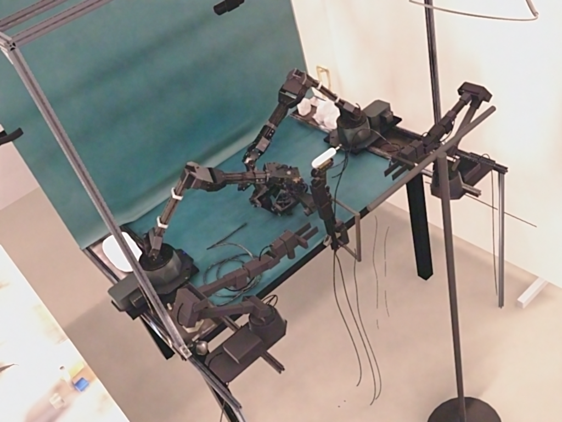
Q: How far away does point (x=276, y=15) sit from the point where this was shot in cm? Answer in JSON.
A: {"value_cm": 242}
Q: Point (x=86, y=99) is it farther from camera than point (x=276, y=45)? Answer in JSON.
A: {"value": false}
Q: How far into the scene is point (x=260, y=146), counting from the camera in cm? Answer in JSON.
A: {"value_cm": 205}
Q: the camera and point (x=195, y=44) less than 100 cm apart? Answer in JSON.
A: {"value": false}
Q: Would you say point (x=103, y=151) sits under 500 cm away from the camera? Answer in JSON.
A: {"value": true}
Q: How far away does point (x=283, y=279) sit from the point where this was shot in cm? Answer in JSON.
A: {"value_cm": 194}
